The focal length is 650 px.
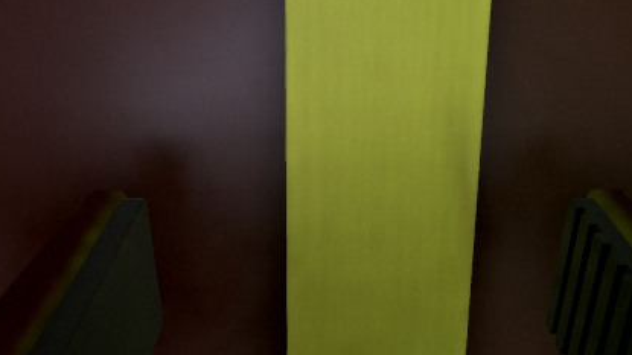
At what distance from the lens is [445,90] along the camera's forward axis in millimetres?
92

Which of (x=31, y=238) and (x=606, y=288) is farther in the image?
(x=31, y=238)

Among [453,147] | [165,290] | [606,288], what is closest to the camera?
[606,288]

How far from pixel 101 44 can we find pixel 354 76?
0.140ft

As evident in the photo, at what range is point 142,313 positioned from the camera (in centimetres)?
8.2

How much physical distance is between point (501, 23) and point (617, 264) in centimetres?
4.9

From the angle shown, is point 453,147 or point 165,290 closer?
point 453,147

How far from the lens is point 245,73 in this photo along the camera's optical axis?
10.6 cm

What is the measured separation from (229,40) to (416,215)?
0.041 m

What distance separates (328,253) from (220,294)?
0.027 m

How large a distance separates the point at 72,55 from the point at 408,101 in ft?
0.180

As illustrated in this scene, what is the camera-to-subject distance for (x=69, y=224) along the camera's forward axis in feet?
0.247

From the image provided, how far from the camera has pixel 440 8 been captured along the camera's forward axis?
0.089 meters

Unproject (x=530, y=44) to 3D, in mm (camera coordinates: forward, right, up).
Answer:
(104, 35, 21)

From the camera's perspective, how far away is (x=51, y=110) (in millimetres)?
107

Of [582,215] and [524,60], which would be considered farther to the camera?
[524,60]

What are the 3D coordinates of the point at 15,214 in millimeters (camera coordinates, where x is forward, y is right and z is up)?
(112, -52, -6)

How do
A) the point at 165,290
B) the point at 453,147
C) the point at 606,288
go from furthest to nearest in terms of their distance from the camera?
the point at 165,290, the point at 453,147, the point at 606,288

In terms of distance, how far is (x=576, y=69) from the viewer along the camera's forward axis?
10.5cm

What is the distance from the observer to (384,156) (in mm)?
94

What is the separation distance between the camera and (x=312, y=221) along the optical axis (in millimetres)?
97

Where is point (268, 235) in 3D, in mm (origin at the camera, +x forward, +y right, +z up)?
(112, -8, -10)

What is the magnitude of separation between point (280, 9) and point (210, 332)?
0.058m
